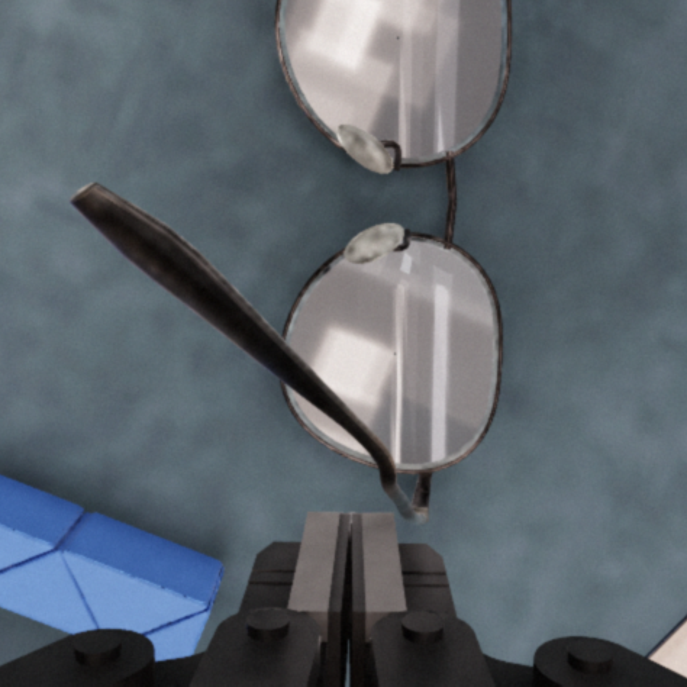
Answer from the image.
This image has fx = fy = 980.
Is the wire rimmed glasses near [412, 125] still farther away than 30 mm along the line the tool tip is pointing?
Yes.
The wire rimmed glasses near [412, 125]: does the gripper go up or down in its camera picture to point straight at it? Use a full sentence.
In the camera picture, the vertical way to aim at the wire rimmed glasses near [412, 125] is up.
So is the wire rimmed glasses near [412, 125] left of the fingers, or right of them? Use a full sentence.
To center on the wire rimmed glasses near [412, 125], the arm must translate right.
